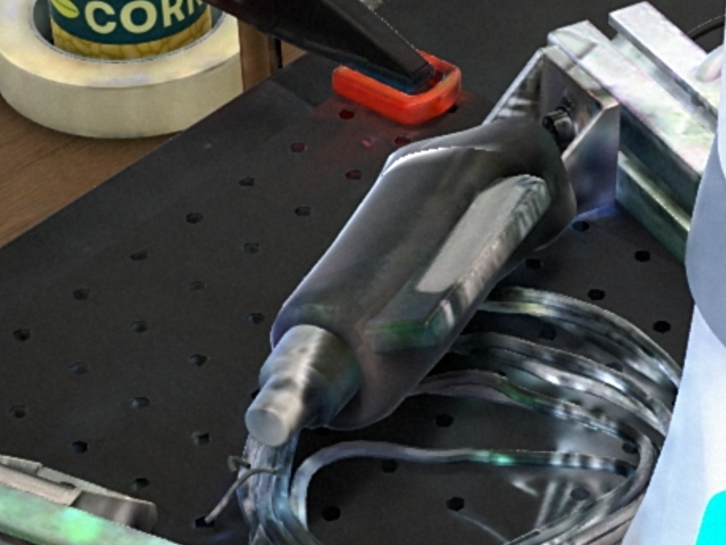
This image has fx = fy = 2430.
> Could you estimate how far the dark handheld controller at pixel x=380, y=282 is from the camera (cm)? A rough figure will do.
Approximately 67 centimeters.
> Range to point x=696, y=129 (cm)? A rough figure will do.
Looks like 76 centimeters.
> What distance is point x=224, y=178 from the camera at (cm)? A rough figure will do.
It's about 81 centimeters away.
> How far into the scene is point x=232, y=105, counting from the camera (cm)? A rough figure will do.
It's roughly 87 centimeters from the lens.
> Camera distance of point x=512, y=102 (cm)? A rough figure will do.
80 centimeters.
> How far does point x=482, y=396 sit from the dark handheld controller at pixel x=380, y=282 (cm)? A rough figure will do.
Estimated: 6 centimeters.
> Say whether point x=50, y=299 is located less than 100 centimeters from the camera that shot this.
yes
> Find the distance between point x=482, y=396 and the camera. Measure in cm. A rough figure will do.
Approximately 71 centimeters.
